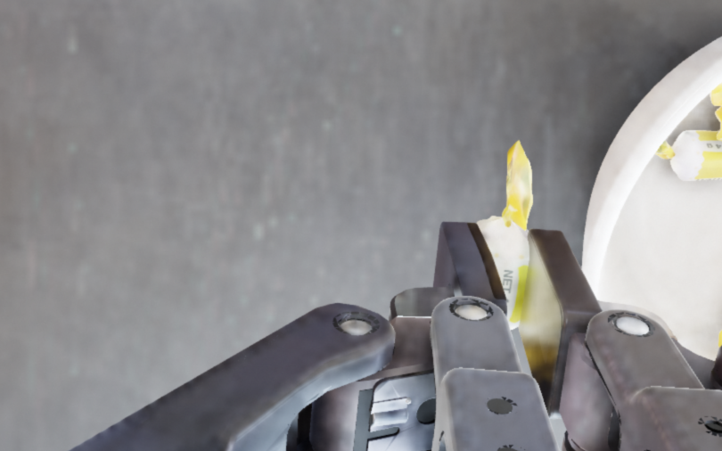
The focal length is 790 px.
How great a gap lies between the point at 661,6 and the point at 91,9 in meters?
0.182

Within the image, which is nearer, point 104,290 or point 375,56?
point 375,56

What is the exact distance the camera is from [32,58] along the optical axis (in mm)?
262

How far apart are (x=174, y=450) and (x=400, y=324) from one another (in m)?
0.050

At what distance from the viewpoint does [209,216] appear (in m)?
0.282

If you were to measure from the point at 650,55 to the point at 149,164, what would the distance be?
171mm

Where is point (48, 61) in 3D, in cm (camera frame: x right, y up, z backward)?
(-10.3, 5.4, -26.2)

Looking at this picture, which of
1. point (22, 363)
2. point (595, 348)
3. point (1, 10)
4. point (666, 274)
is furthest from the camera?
point (22, 363)

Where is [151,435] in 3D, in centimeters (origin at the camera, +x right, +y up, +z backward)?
(-2.4, -2.4, -8.9)

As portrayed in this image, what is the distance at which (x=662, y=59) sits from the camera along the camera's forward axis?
10.20 inches

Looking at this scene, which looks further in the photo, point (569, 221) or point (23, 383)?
point (23, 383)

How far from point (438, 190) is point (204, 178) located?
8.2 cm

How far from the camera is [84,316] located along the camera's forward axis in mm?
298

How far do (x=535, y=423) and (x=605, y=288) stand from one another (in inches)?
6.98

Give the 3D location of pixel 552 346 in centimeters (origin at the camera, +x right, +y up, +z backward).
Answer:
(3.3, -2.1, -13.6)

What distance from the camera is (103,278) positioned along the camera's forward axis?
29.2cm

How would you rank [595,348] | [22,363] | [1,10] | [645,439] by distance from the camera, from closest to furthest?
1. [645,439]
2. [595,348]
3. [1,10]
4. [22,363]

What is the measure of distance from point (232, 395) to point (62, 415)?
24.8 cm

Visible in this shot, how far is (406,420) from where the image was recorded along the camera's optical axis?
4.62 inches

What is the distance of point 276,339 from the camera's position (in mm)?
110

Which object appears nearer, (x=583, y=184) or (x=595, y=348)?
(x=595, y=348)

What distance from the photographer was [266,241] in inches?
11.24

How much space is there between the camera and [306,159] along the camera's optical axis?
0.274 meters
